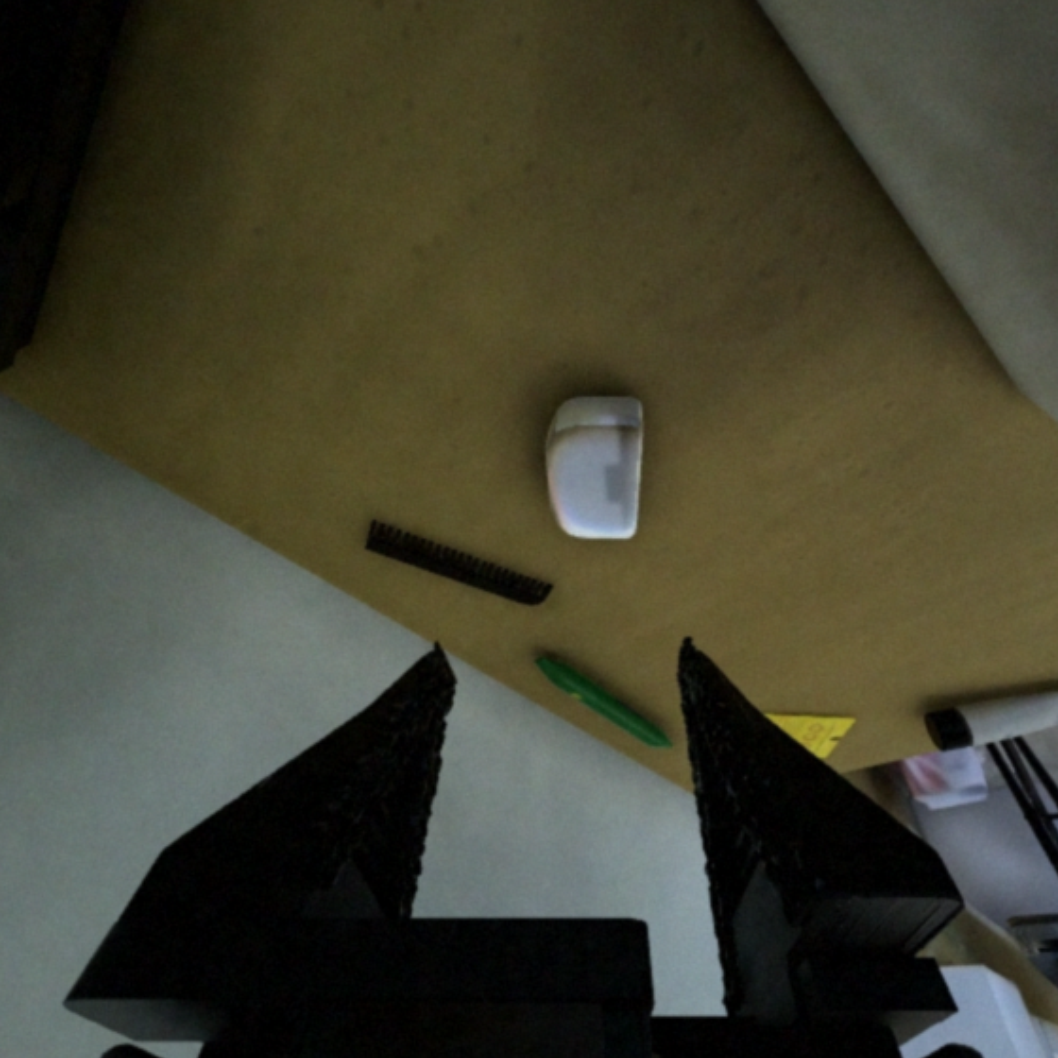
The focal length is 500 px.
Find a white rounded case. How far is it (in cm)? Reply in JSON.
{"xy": [579, 444], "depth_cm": 19.0}
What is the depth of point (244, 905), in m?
0.07
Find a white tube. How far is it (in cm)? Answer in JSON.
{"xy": [1055, 709], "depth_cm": 31.9}
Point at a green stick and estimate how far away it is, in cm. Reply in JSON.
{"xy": [562, 671], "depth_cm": 32.6}
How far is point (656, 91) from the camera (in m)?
0.14
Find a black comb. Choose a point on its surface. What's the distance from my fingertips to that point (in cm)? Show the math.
Where the fingertips would meet: at (566, 662), depth ≈ 14.5 cm
Black comb: at (401, 550), depth ≈ 26.6 cm
Ahead = object depth − fingertip depth = 26.6 − 14.5 = 12.1 cm
Right of the fingertips ≈ -9.1 cm
Down from the fingertips ≈ -3.5 cm
Total distance = √(ahead² + right² + down²) = √(12.1² + (-9.1)² + (-3.5)²) = 15.5 cm
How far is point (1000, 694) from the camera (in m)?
0.34
